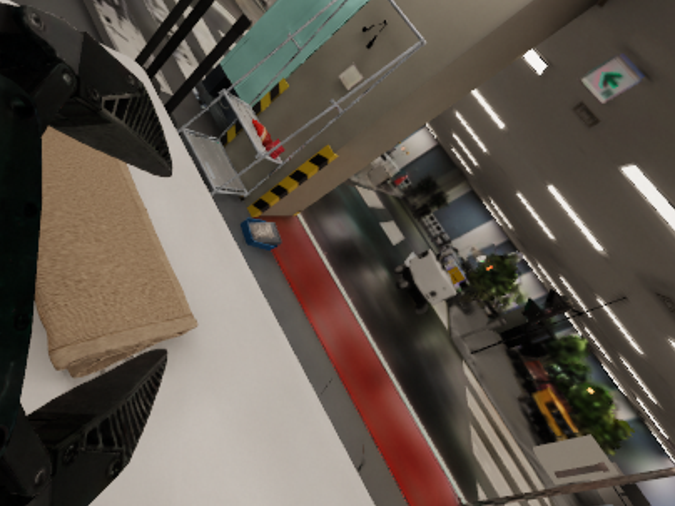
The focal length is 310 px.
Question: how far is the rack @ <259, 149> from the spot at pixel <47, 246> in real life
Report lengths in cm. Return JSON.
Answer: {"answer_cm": 177.3}

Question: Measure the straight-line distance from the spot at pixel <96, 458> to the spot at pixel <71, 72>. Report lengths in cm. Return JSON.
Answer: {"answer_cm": 12.6}

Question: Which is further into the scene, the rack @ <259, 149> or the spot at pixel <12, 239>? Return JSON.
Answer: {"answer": "rack @ <259, 149>"}

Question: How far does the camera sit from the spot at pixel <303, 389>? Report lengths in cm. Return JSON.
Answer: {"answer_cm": 59.1}

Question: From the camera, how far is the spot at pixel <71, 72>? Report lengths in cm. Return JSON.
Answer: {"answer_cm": 7.9}

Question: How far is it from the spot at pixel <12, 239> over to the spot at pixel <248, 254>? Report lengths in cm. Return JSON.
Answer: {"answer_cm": 205.9}

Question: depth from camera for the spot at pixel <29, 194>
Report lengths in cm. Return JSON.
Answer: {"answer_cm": 5.6}

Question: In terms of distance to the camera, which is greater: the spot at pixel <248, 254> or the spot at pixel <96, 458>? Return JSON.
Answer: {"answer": "spot at pixel <248, 254>"}

